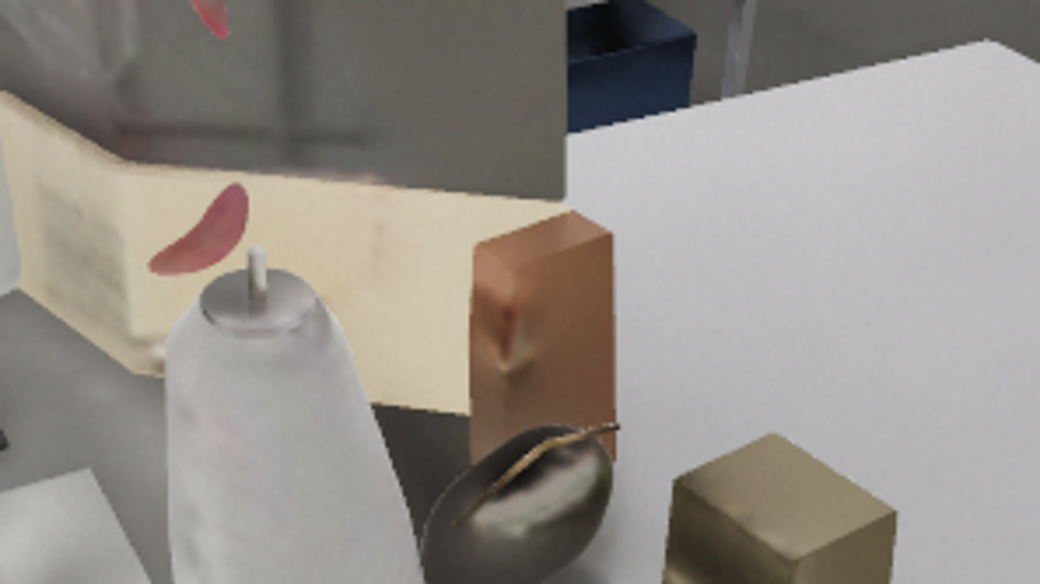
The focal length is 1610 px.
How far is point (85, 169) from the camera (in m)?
0.782
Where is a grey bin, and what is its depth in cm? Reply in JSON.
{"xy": [96, 8], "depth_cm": 71.6}
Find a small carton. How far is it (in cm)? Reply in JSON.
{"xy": [765, 561], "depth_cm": 60.3}
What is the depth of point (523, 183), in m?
0.722
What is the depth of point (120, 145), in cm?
75.4
